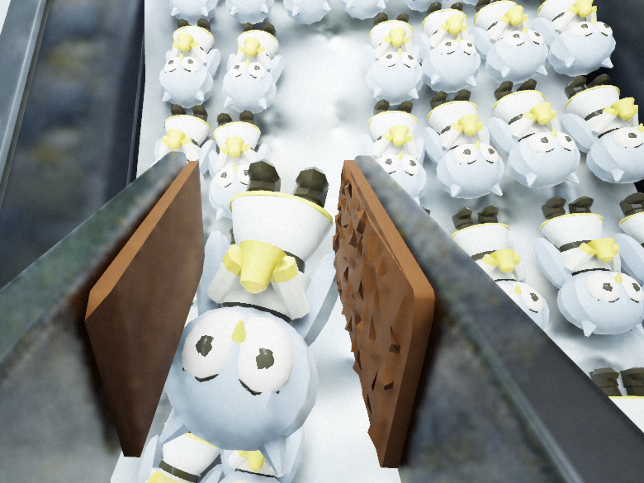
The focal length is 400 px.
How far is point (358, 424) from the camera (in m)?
0.165
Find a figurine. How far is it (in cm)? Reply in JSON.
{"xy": [262, 394], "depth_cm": 6.6}
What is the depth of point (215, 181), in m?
0.189
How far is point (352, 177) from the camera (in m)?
0.072
